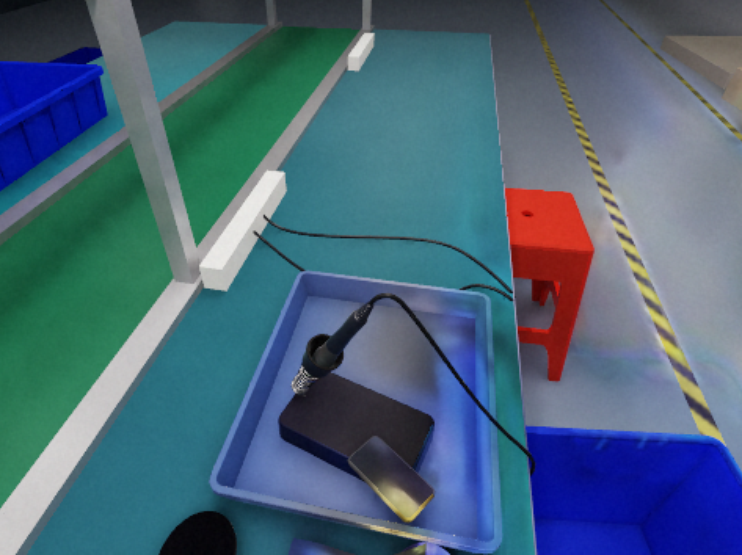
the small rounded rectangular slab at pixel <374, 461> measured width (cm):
4.2
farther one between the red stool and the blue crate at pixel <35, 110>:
red stool
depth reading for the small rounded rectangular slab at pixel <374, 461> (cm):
45.8
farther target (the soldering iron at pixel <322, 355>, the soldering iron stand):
soldering iron stand
